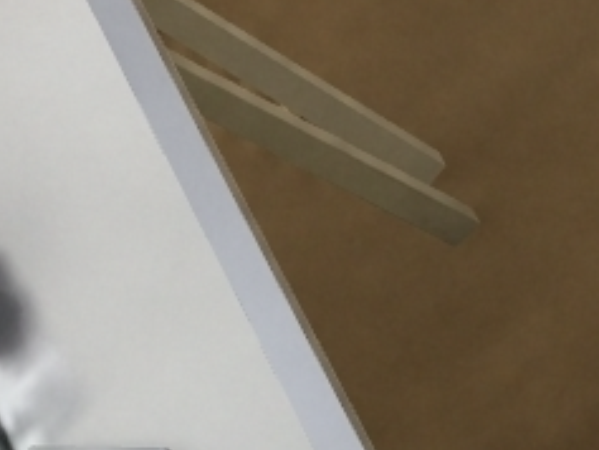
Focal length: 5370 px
### Depth comparison between the spot at pixel (168,152) and the spot at pixel (461,377): which is farther?
the spot at pixel (461,377)

### How far back from the lens is the spot at pixel (29,370)?
approx. 433 centimetres

### dist the spot at pixel (205,309) to the spot at pixel (291,120)?
approx. 87 centimetres

### Tell me the distance from the viewpoint to the spot at pixel (56,294).
approx. 436 centimetres

### Estimate the extra distance from the camera to the spot at pixel (291,120) compared with the spot at pixel (120,203).
approx. 70 centimetres

